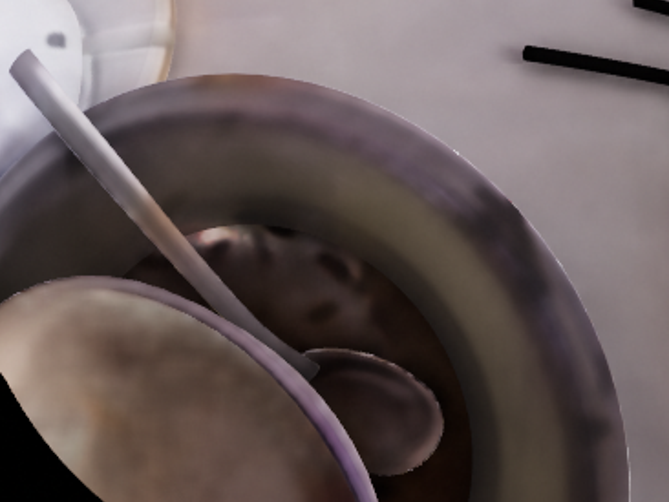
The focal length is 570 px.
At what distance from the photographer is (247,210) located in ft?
0.66

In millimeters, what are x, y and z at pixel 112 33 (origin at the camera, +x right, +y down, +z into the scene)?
(-101, -95, 228)

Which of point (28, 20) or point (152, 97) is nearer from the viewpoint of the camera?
point (152, 97)

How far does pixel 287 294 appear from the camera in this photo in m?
0.19

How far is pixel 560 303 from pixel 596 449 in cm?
3.3

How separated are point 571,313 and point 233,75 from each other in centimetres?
10.5

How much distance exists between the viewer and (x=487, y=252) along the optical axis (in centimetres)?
12.6

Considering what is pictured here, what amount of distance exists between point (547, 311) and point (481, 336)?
0.04m

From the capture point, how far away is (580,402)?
0.11 metres

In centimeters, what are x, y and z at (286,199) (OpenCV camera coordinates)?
(-1.6, -1.7, 19.0)

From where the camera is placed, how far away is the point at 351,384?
0.18 m

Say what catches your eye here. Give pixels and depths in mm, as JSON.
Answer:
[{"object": "steel spoon", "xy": [373, 409], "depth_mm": 178}]

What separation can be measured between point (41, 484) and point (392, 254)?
0.552 feet

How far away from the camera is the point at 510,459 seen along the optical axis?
150 mm

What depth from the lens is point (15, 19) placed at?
0.587 ft

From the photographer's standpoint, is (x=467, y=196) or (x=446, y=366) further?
(x=446, y=366)

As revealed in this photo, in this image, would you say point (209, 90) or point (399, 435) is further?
point (399, 435)

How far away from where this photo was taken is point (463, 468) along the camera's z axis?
0.17 m
